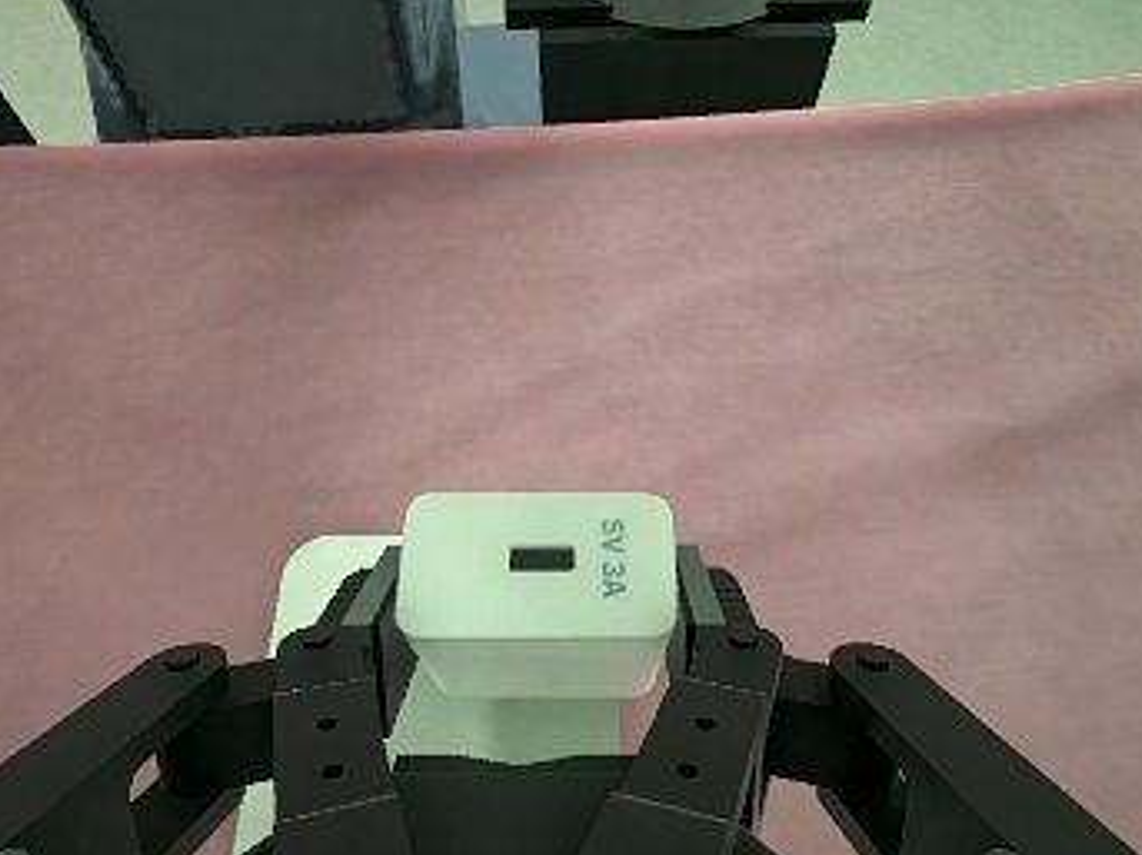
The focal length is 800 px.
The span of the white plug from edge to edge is 50 millimetres.
